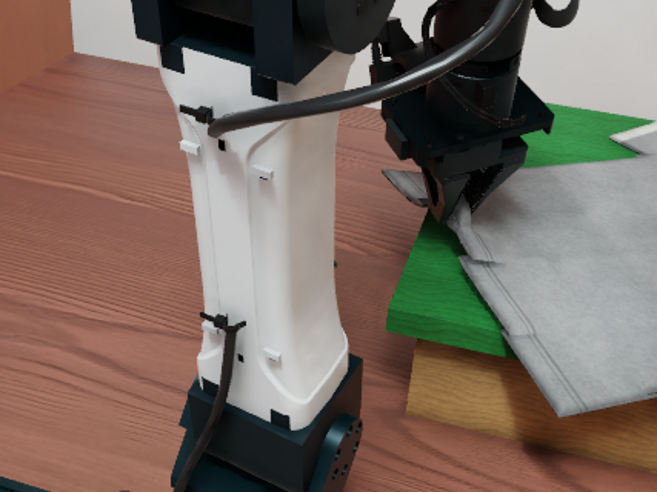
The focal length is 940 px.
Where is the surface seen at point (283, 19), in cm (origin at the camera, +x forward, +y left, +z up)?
(29.9, 1.4, 7.2)

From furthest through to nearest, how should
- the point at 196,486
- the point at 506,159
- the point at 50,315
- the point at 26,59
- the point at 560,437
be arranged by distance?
the point at 26,59 → the point at 50,315 → the point at 560,437 → the point at 506,159 → the point at 196,486

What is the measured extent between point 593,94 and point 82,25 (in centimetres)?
69.1

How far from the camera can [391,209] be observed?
98.9 centimetres

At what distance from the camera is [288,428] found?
0.445 metres

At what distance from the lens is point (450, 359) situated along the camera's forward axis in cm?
67.6

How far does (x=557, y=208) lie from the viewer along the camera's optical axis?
2.546ft

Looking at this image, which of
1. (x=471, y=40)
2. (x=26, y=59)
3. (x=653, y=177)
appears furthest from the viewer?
(x=26, y=59)

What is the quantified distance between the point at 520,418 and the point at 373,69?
0.906 feet

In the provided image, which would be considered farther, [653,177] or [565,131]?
[565,131]

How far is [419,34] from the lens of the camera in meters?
1.157

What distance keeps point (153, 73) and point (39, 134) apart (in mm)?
237

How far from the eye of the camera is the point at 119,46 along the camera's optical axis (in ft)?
4.251

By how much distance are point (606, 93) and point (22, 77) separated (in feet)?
2.419

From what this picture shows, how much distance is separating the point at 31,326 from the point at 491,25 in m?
0.582

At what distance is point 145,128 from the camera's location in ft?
3.675

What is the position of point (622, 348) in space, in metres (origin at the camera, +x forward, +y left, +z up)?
(0.615, -0.192, -0.067)

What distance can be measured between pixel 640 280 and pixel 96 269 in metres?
0.470

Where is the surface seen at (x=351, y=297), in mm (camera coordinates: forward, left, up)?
(843, -21, -46)

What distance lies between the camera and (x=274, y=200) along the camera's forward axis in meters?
0.362

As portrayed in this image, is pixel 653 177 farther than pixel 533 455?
Yes

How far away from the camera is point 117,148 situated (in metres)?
1.069

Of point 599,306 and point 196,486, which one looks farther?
point 599,306
